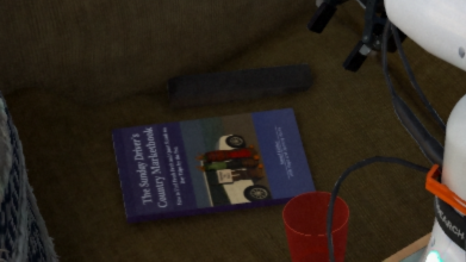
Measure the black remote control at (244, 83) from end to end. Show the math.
Actual span ≈ 18.3 cm
Endpoints: (168, 94), (310, 74)
Span in the image = √((310 − 168)² + (94 − 74)²) = 143 px
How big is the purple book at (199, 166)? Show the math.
Actual span ≈ 22.7 cm
Endpoints: (119, 176), (305, 153)
Span in the image = √((305 − 119)² + (176 − 153)²) = 187 px
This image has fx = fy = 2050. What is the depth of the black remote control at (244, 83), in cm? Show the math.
Distance = focal length × actual span ÷ span in the image = 2050 × 18.3 ÷ 143 = 262.3 cm
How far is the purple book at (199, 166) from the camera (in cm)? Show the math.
Distance = focal length × actual span ÷ span in the image = 2050 × 22.7 ÷ 187 = 248.9 cm
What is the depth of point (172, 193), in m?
2.441
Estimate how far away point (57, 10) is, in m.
2.459
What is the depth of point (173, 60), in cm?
257.6
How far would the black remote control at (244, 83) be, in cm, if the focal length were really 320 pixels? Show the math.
Distance = focal length × actual span ÷ span in the image = 320 × 18.3 ÷ 143 = 41.0 cm
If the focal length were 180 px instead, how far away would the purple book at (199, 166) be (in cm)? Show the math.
Distance = focal length × actual span ÷ span in the image = 180 × 22.7 ÷ 187 = 21.9 cm
